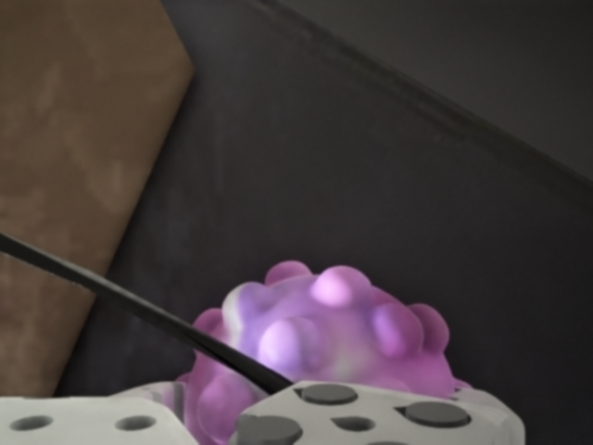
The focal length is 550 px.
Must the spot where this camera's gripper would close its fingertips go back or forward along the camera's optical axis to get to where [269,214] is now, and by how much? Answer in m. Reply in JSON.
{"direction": "forward", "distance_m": 0.043}

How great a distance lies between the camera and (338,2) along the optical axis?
1026 millimetres

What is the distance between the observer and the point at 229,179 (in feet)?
0.561

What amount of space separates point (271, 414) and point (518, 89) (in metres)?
1.019

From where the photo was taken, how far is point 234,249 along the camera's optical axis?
0.165m

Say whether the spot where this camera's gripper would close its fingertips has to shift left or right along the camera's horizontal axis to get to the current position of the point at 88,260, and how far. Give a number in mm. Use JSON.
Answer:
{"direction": "left", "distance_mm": 51}

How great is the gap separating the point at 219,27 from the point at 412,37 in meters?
0.887

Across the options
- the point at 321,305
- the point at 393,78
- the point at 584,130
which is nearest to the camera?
the point at 321,305

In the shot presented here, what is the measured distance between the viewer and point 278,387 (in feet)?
0.250

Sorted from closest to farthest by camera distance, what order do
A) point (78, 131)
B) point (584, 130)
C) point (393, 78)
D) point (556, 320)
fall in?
point (78, 131) → point (556, 320) → point (393, 78) → point (584, 130)

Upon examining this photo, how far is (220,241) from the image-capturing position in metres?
0.166

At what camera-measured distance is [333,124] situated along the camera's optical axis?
172mm

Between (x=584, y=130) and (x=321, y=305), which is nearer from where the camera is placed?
(x=321, y=305)

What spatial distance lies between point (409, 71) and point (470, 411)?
99.5 cm

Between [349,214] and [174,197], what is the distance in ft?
0.180

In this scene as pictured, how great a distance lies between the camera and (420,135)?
169 millimetres

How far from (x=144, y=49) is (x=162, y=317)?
9.5 centimetres

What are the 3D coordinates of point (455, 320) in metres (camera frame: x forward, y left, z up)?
(0.155, -0.045, -0.028)

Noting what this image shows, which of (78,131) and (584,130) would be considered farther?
(584,130)

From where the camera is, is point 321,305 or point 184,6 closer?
point 321,305

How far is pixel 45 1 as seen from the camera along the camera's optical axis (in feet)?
0.344

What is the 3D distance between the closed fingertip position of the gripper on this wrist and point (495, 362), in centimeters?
6.8

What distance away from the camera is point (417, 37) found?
39.13 inches

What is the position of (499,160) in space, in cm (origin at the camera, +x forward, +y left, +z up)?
(16.5, -6.1, 1.9)

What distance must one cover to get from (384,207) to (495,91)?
0.884 meters

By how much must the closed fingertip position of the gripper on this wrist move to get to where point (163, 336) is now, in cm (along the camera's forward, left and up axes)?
(3.7, 3.2, 0.6)

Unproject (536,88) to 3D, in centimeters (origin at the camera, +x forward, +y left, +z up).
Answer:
(95.0, -41.7, 23.3)
